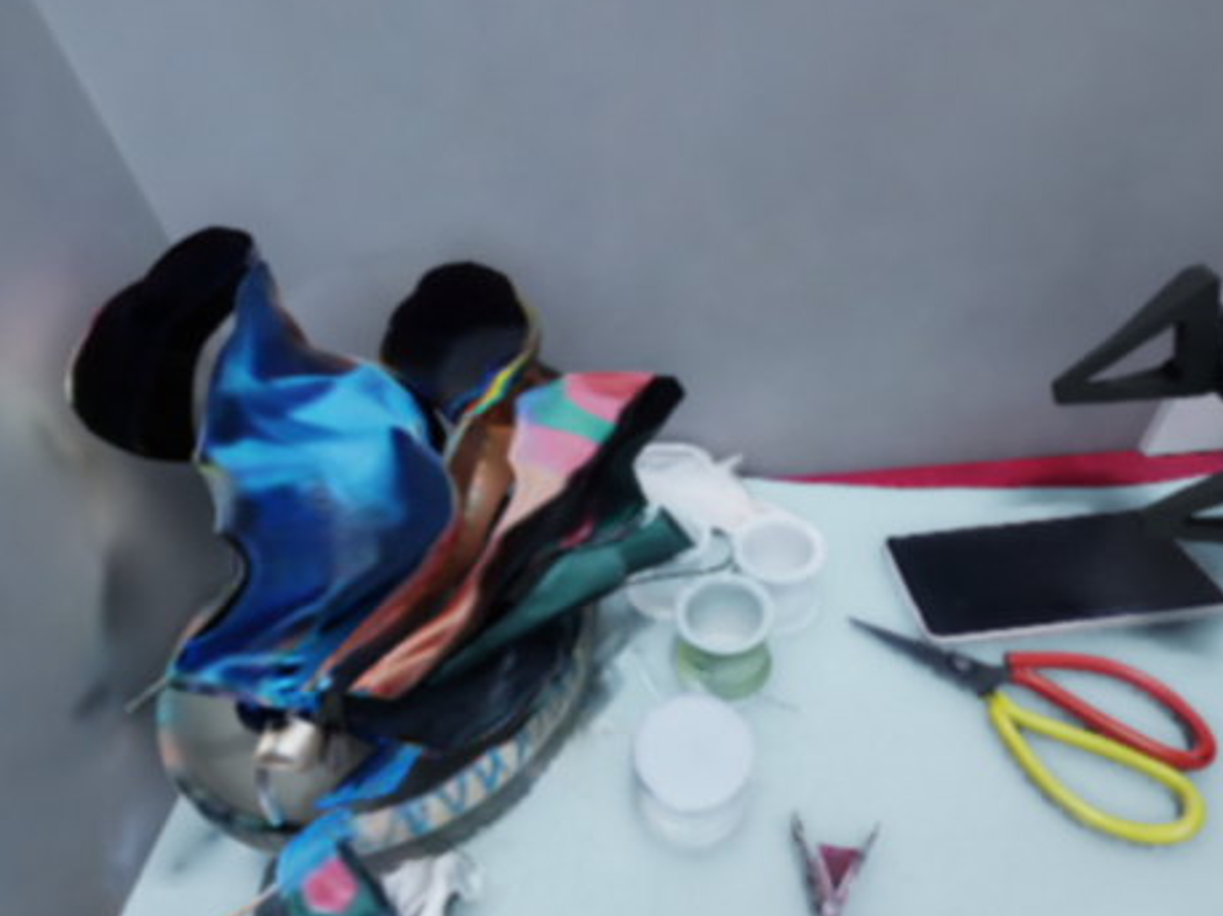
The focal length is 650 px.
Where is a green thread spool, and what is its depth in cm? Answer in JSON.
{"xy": [724, 607], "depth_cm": 33.8}
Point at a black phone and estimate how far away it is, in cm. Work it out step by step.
Pixel: (1093, 564)
Edges: (899, 593), (1195, 559)
Apparent size = √((1195 − 899)² + (593 − 559)²) = 298 px
Actual size ≈ 16.8 cm
Depth = focal length × actual size ÷ apparent size = 650 × 16.8 ÷ 298 = 36.6 cm
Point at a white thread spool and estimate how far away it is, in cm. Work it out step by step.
Pixel: (690, 813)
Edges: (670, 694), (718, 846)
Apparent size = √((718 − 670)² + (846 − 694)²) = 159 px
Actual size ≈ 6.6 cm
Depth = focal length × actual size ÷ apparent size = 650 × 6.6 ÷ 159 = 27.0 cm
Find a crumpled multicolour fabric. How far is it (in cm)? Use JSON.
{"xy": [337, 538], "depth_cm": 23.0}
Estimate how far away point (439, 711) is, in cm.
26.2
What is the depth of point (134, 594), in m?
0.284
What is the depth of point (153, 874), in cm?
27.6
